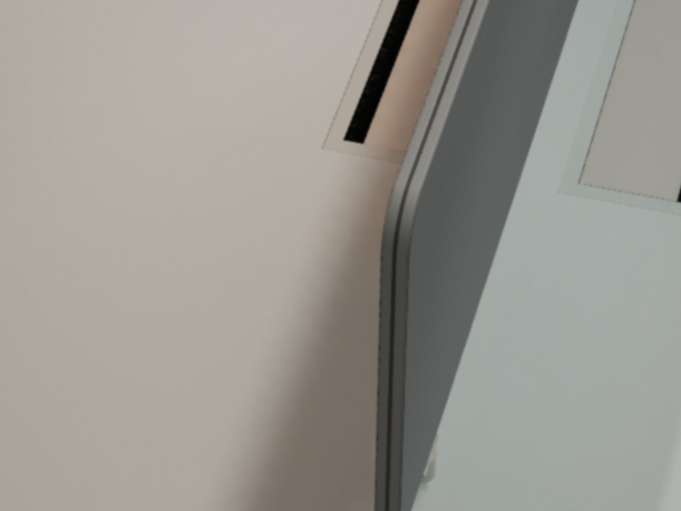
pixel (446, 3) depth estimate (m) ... 2.42
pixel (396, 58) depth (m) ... 2.37
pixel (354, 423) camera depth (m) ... 2.09
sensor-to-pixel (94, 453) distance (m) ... 2.07
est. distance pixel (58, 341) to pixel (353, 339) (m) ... 0.22
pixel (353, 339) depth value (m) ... 2.15
